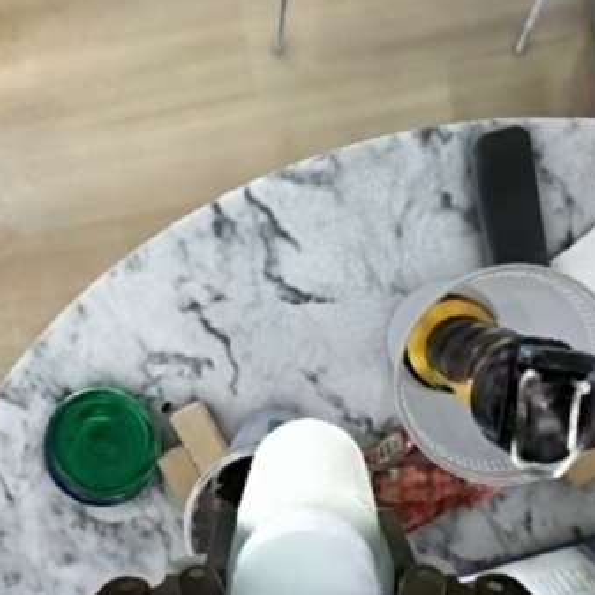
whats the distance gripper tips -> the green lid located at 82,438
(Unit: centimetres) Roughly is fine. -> 28 cm
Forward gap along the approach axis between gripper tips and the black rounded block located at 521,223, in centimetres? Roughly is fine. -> 20 cm
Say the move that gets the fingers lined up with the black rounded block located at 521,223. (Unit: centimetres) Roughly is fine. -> right: 15 cm, then up: 12 cm
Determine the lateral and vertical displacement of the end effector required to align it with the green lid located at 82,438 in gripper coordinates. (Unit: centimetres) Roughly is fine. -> left: 17 cm, then down: 4 cm
